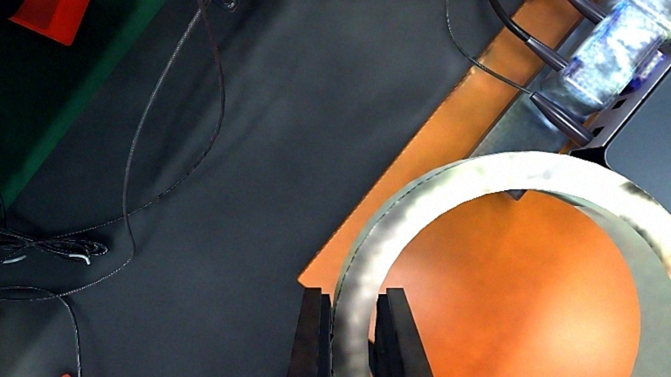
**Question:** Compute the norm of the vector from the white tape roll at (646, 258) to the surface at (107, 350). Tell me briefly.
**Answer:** ~0.252 m

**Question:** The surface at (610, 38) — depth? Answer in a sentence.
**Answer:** It's 0.154 m away.

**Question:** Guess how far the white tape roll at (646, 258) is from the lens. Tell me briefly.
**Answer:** Approximately 0.090 m.

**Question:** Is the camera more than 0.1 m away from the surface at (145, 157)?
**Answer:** Yes

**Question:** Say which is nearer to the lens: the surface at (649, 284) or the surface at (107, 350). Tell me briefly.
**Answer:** The surface at (649, 284).

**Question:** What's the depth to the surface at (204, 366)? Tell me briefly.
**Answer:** About 0.203 m.

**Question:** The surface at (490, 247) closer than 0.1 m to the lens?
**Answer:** No

